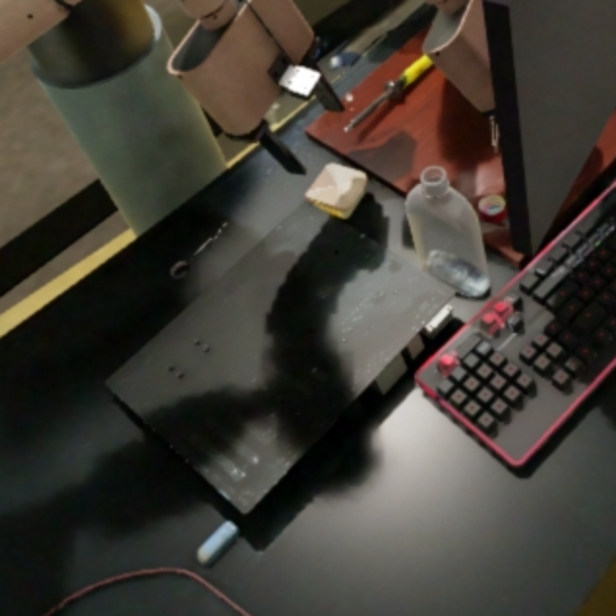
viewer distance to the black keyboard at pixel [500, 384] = 0.94 meters
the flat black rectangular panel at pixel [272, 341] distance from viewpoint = 1.04 meters
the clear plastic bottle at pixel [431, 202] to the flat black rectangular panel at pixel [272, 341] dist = 0.23 meters
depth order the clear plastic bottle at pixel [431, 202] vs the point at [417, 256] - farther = the point at [417, 256]
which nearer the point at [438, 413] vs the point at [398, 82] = the point at [438, 413]
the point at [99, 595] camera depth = 0.97 meters
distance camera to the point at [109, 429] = 1.06 meters
